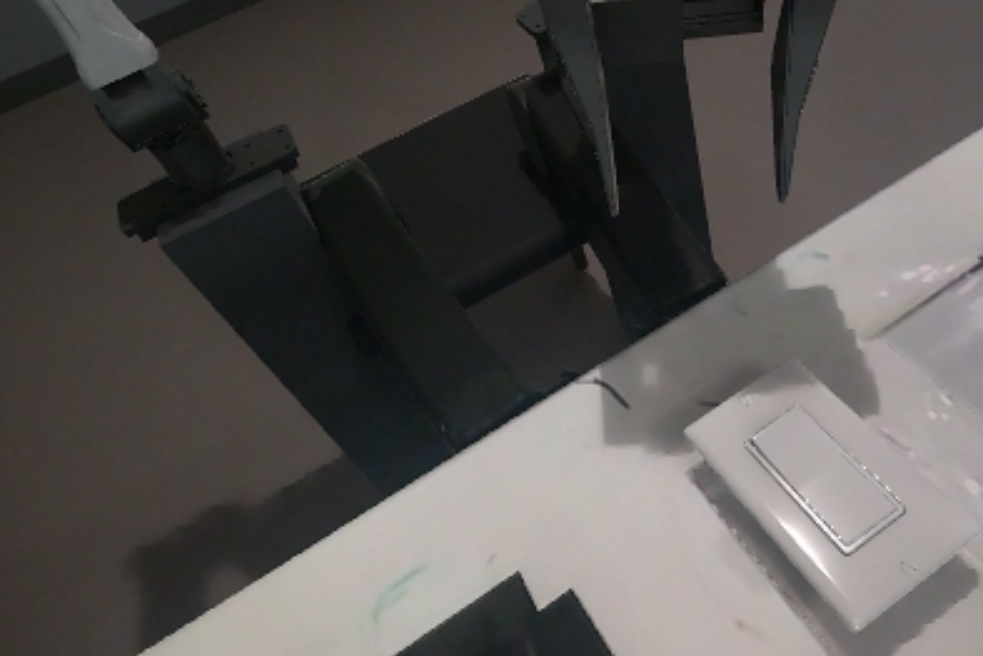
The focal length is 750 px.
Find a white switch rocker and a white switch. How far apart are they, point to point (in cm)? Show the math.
White switch rocker: pixel (839, 507), depth ~ 30.9 cm
White switch: pixel (857, 602), depth ~ 28.5 cm
Offset across the image ~ 2.9 cm
Depth offset = 30.9 - 28.5 = 2.4 cm
Distance = sqrt(offset across the image**2 + depth offset**2) = sqrt(2.9**2 + 2.4**2) = 3.8 cm
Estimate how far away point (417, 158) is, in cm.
115.2
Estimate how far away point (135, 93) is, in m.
0.711
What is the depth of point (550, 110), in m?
0.925
